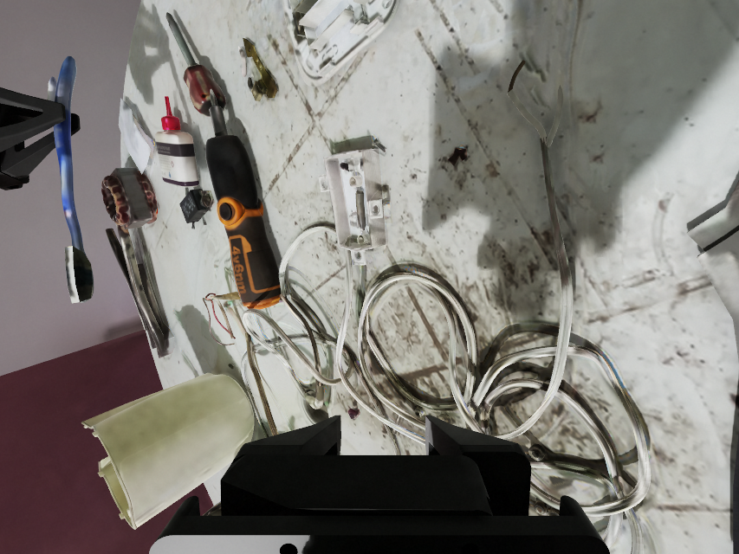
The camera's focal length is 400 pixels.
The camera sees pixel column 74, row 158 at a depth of 126.9 centimetres.
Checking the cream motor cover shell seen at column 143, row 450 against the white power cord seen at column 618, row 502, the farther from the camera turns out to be the cream motor cover shell.
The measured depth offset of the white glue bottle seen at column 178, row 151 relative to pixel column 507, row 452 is 36.3 centimetres.
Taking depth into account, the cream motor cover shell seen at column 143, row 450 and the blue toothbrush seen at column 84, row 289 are 23.0 centimetres apart.
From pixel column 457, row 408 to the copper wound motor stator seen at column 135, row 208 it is 54.0 centimetres.
